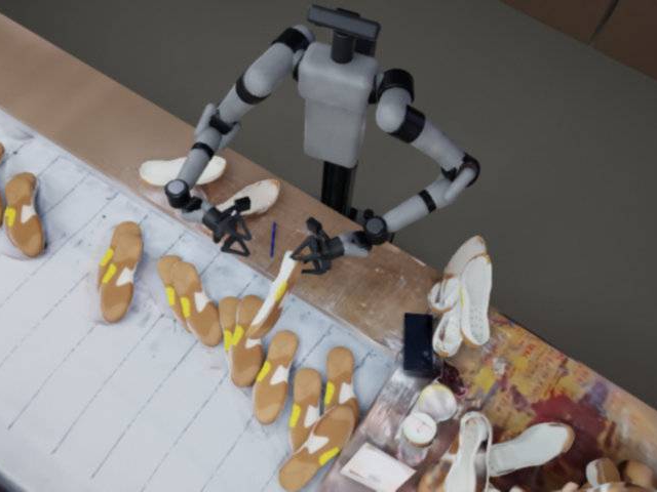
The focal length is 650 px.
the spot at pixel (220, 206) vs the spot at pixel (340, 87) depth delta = 0.33 m.
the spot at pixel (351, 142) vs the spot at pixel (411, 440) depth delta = 0.36 m.
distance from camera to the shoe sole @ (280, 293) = 1.65 m.
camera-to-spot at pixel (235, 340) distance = 1.80 m.
